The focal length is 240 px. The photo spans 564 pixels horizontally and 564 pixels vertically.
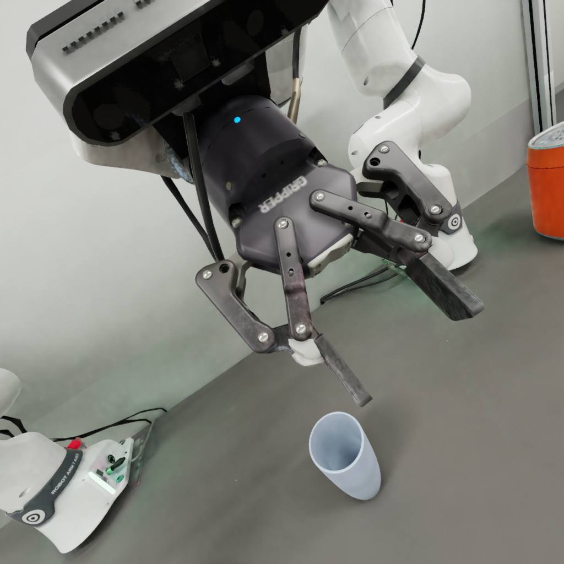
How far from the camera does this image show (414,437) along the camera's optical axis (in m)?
0.38

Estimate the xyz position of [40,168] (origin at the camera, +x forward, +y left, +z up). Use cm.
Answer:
(53.9, 53.2, 24.9)

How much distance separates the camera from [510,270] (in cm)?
54.4

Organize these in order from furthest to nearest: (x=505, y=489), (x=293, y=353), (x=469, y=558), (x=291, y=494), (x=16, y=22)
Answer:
(x=16, y=22)
(x=291, y=494)
(x=505, y=489)
(x=469, y=558)
(x=293, y=353)

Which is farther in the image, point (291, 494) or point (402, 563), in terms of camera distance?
point (291, 494)

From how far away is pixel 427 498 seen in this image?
31.5 centimetres

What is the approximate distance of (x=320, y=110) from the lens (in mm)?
668

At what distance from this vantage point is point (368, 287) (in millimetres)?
763

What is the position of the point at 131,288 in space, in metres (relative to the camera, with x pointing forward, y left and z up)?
(0.656, 0.402, -0.018)

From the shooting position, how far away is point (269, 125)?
0.13 metres

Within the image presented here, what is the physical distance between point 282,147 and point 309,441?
363mm

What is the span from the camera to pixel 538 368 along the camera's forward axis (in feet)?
1.21

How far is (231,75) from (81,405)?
0.91m

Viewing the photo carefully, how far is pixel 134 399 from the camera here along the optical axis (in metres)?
0.74

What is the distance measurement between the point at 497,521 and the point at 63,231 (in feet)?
2.97

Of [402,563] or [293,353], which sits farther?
[402,563]

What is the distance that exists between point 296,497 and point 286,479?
0.112 feet

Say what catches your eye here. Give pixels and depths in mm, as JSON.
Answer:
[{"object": "light blue cup", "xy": [354, 456], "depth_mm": 385}]
